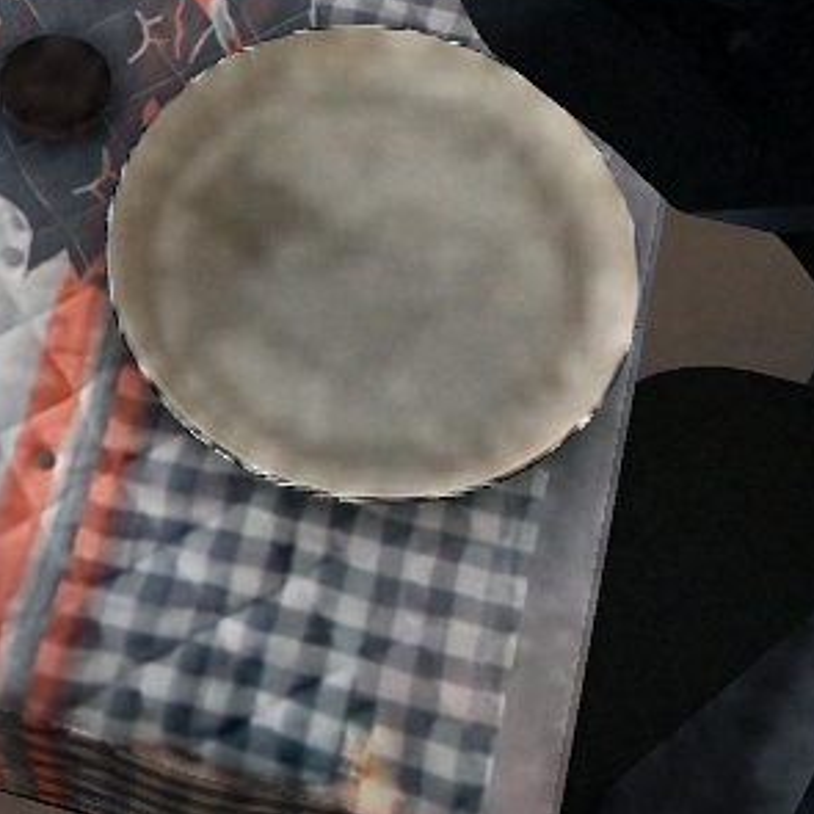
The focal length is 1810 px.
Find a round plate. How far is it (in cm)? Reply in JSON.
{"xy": [304, 222], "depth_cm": 69.1}
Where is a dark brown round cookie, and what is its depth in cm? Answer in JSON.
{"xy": [34, 78], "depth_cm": 71.3}
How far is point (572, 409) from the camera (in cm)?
64.3
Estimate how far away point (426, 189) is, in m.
0.699
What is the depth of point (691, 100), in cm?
35.9
